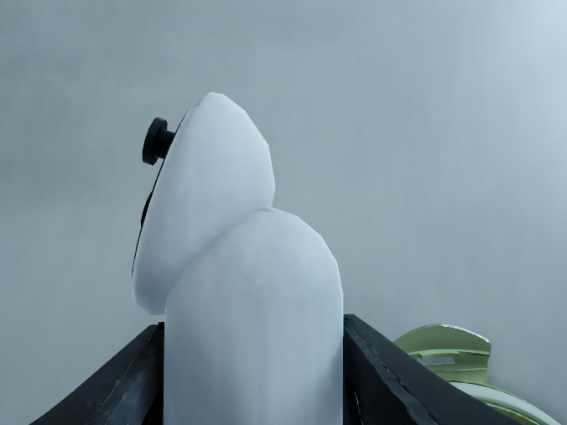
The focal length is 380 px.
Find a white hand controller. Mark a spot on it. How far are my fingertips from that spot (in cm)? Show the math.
Where the fingertips would meet: at (253, 340), depth ≈ 9.2 cm
White hand controller: at (234, 327), depth ≈ 6.7 cm
Forward = object depth - fingertip depth = 6.7 - 9.2 = -2.5 cm
Right of the fingertips ≈ -0.3 cm
Down from the fingertips ≈ -1.2 cm
Total distance = √(forward² + right² + down²) = √((-2.5)² + (-0.3)² + (-1.2)²) = 2.8 cm
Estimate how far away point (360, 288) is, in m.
0.21
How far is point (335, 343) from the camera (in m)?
0.07
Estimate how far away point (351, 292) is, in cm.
20.8
